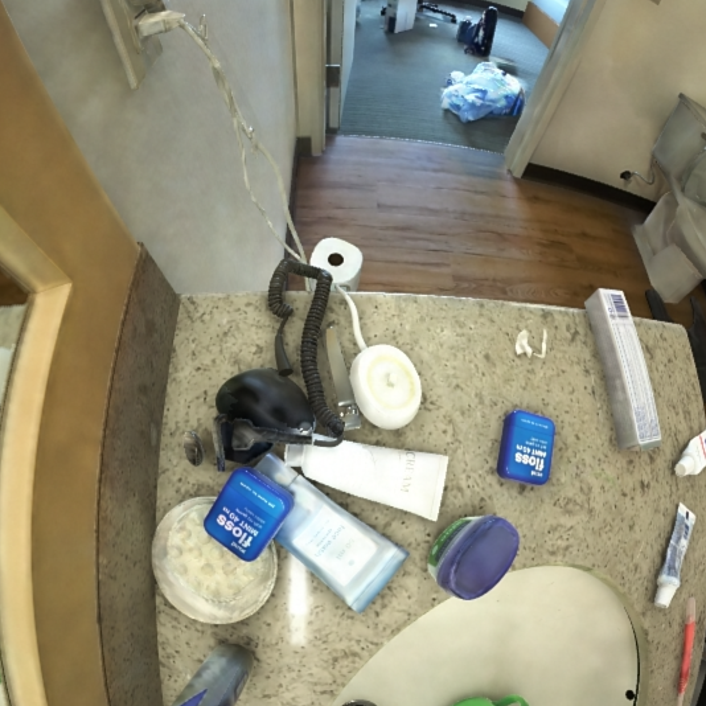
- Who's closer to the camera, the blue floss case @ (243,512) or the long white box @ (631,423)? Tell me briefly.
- The blue floss case, it seems.
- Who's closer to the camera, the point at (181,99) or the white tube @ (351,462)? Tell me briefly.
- The white tube @ (351,462), it seems.
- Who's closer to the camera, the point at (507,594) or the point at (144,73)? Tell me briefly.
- The point at (144,73), it seems.
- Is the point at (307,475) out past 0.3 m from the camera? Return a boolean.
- False
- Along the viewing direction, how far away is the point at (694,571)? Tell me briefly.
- I'd say 0.232 m.
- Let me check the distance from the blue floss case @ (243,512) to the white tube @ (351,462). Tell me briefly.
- It comes to 0.073 m.
